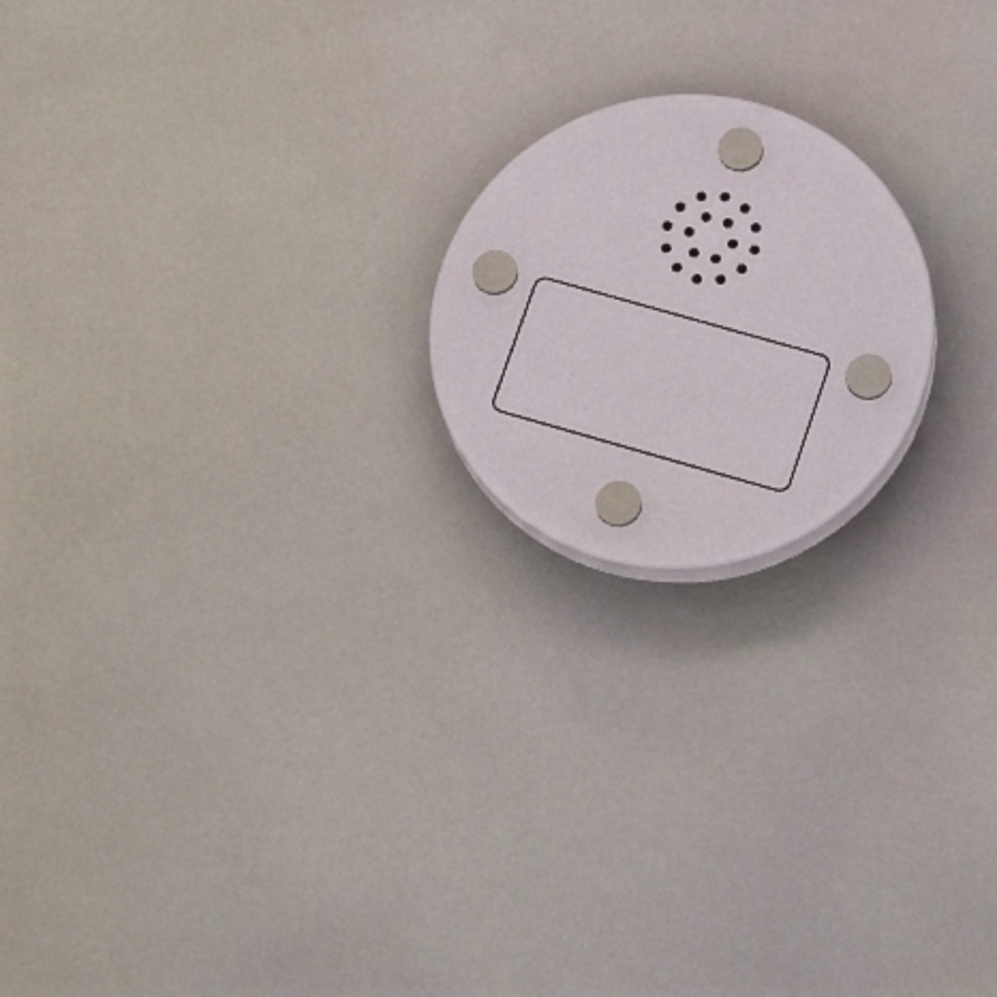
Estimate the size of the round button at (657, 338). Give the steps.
Actual size ~ 8.8 cm
Opposite edges: (430, 338), (936, 338)
Size in pixels = 936 - 430 = 506 px
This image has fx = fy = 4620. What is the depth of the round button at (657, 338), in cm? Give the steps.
Depth = focal length * actual size / size in pixels = 4620 * 8.8 / 506 = 80.3 cm
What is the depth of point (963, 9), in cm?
86.3
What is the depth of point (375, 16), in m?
0.87
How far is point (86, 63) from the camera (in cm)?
87.3
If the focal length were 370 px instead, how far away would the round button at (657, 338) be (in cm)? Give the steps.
Depth = focal length * actual size / size in pixels = 370 * 8.8 / 506 = 6.4 cm
